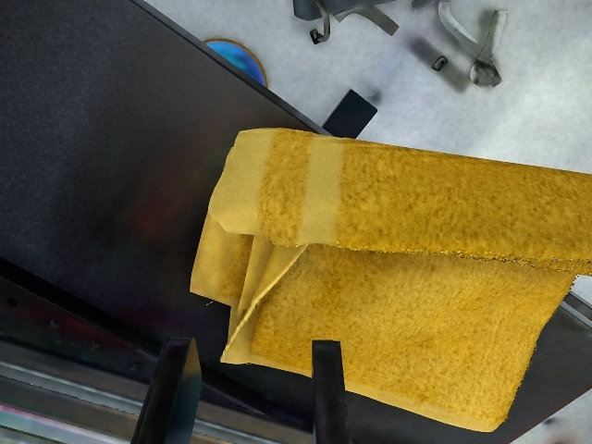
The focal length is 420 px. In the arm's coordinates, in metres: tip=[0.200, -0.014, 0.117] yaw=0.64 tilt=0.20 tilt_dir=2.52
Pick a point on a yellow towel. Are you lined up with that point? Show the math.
Yellow towel: at (363, 223)
Going straight down, the gripper lands at: (283, 221)
Error right in the image ≈ 0.033 m
Error up in the image ≈ 0.016 m
Image right, in the arm's axes = (cos(yaw), sin(yaw)) = (cos(0.64), sin(0.64)) = (0.802, 0.597)
Image up, in the arm's axes = (-sin(yaw), cos(yaw)) = (-0.597, 0.802)
Move = error right * image right + error up * image up = 0.033 * (0.802, 0.597) + 0.016 * (-0.597, 0.802) = (0.017, 0.033) m
Goal = tip + move = (0.200, -0.014) + (0.017, 0.033) = (0.217, 0.019) m
Length of the move = sqrt(0.017^2 + 0.033^2) = 0.037 m
Lined up (within 0.02 m)? 0.037 >= 0.02, so no
